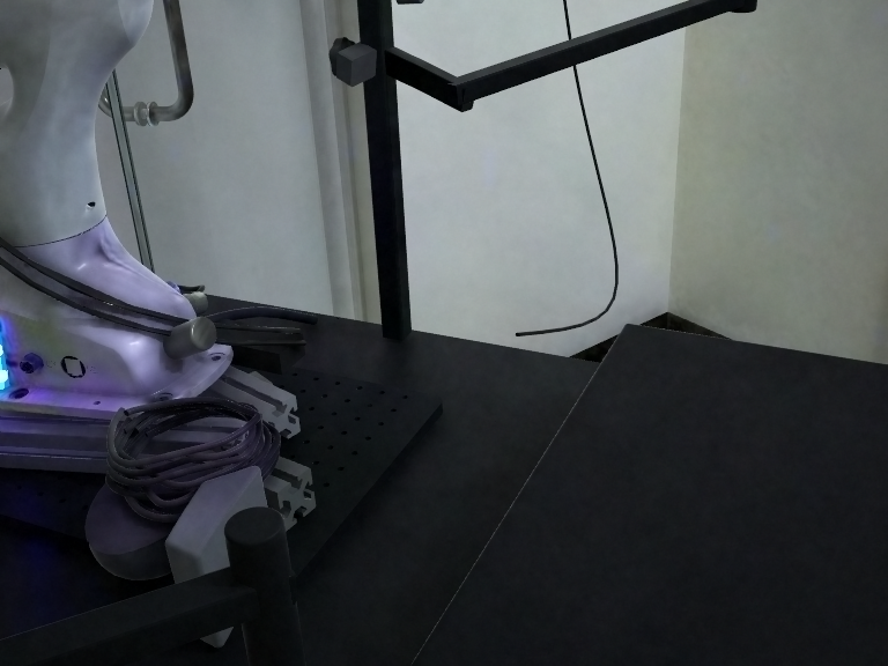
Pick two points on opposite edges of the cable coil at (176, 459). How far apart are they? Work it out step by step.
True span ≈ 13.0 cm
Endpoints: (107, 459), (278, 459)
Apparent span = 278 - 107 = 171 px
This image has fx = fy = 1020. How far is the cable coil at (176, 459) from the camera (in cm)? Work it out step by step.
Distance = focal length · true span / apparent span = 1020 · 13.0 / 171 = 77.5 cm
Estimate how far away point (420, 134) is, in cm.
188.5
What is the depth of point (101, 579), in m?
0.802
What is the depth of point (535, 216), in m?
2.148
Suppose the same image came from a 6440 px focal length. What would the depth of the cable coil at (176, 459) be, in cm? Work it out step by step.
Distance = focal length · true span / apparent span = 6440 · 13.0 / 171 = 489.6 cm
